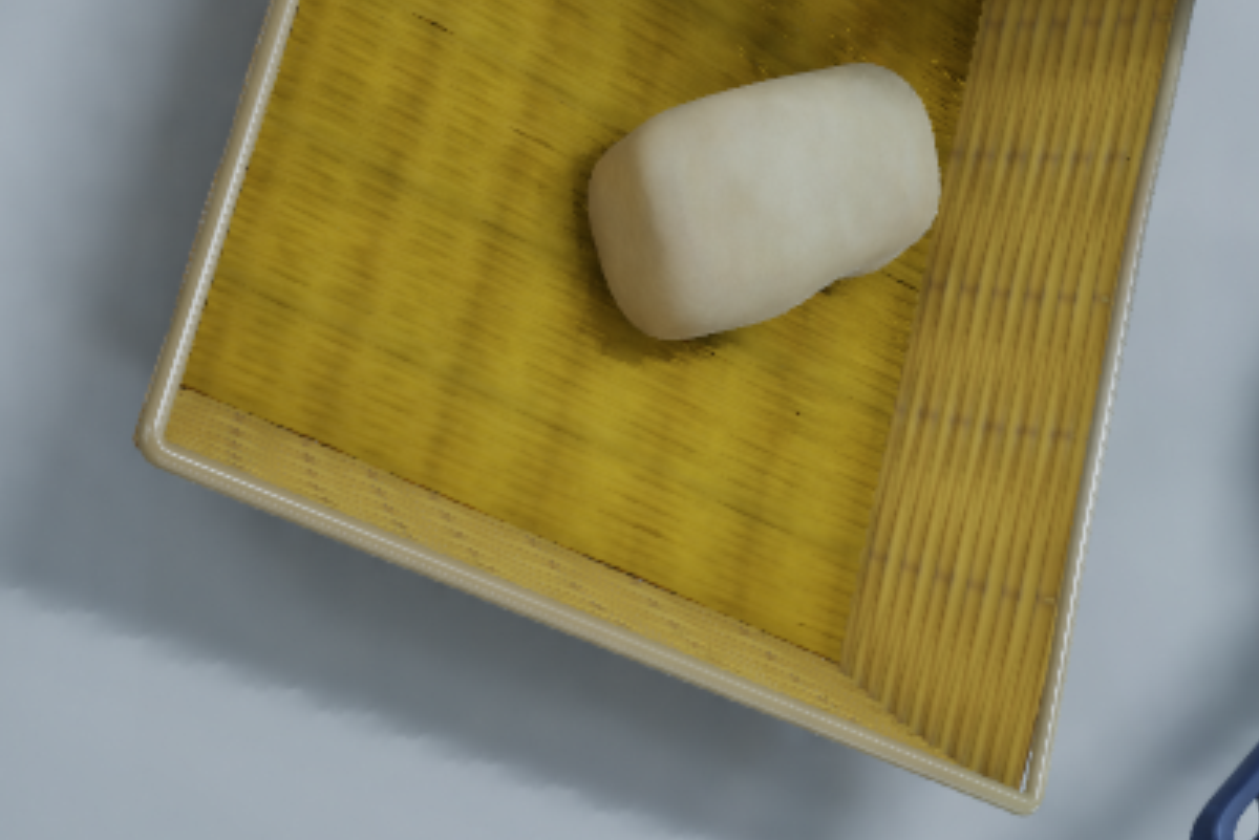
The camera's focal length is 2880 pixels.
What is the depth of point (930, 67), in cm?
88.0
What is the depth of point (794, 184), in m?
0.786
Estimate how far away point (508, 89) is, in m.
0.781
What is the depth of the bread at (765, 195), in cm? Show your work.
Physical size ≈ 6.2 cm
Opposite edges: (735, 88), (797, 304)
Apparent size = sqrt((797 - 735)^2 + (304 - 88)^2) = 225 px
Depth = focal length * physical size / apparent size = 2880 * 6.2 / 225 = 79.4 cm
